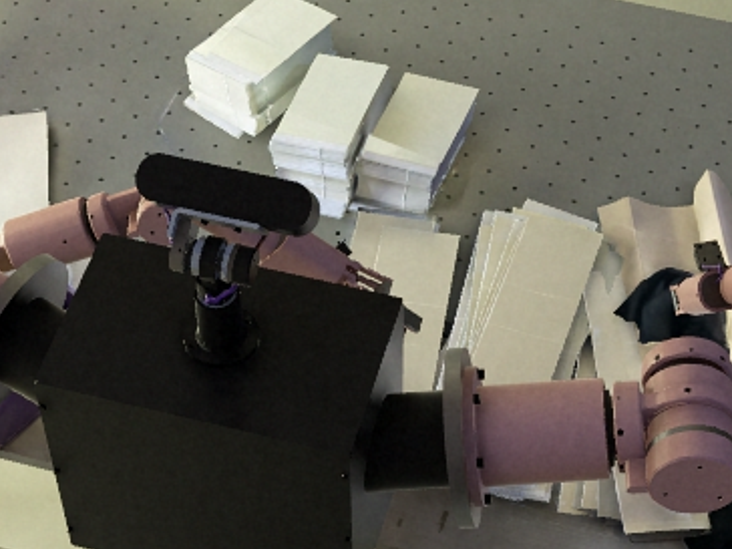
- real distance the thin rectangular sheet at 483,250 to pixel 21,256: 0.60 m
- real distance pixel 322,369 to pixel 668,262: 0.86 m
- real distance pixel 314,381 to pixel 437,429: 0.12 m
